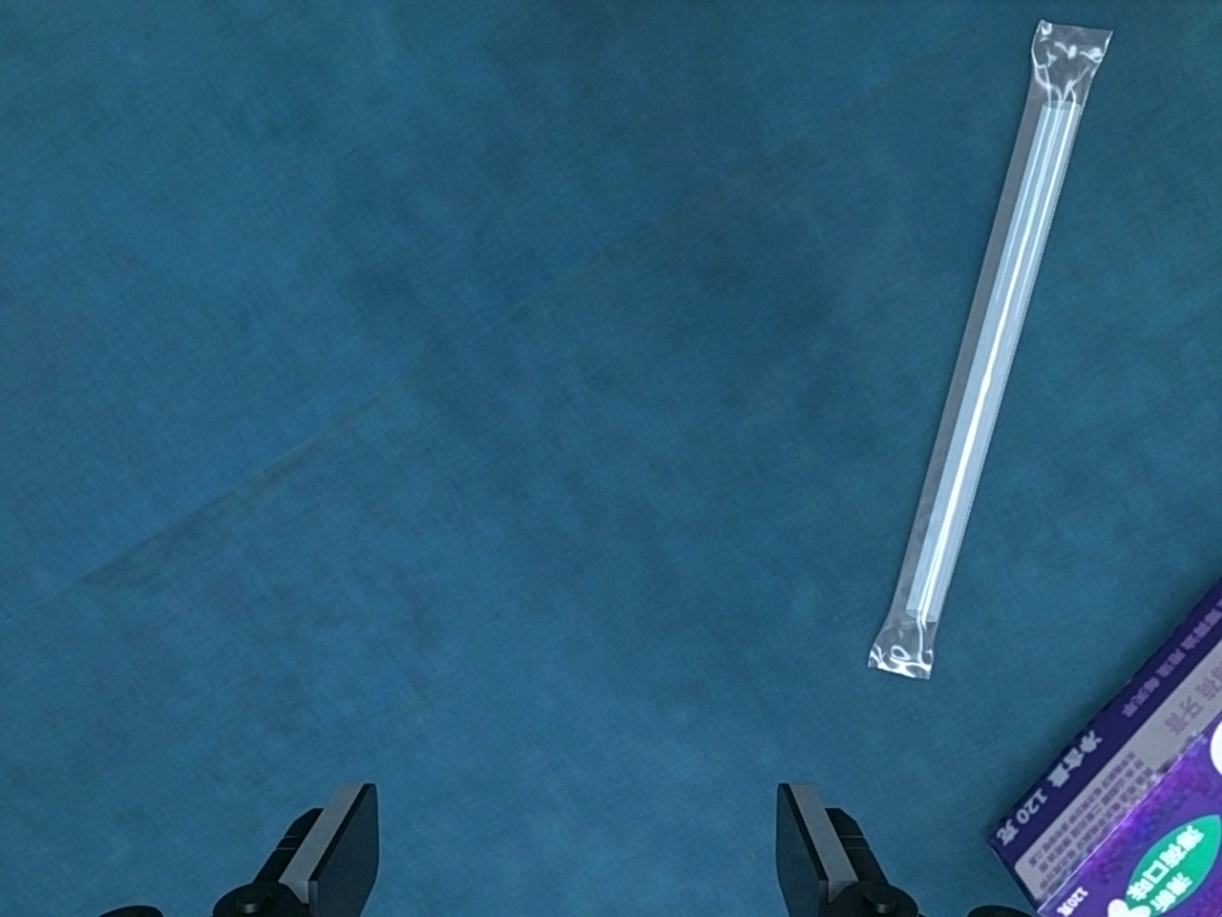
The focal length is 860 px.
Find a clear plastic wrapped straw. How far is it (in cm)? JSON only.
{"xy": [936, 522], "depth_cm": 30.8}
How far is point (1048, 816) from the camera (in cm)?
32.6
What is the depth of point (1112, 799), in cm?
30.7
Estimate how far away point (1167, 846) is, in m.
0.30
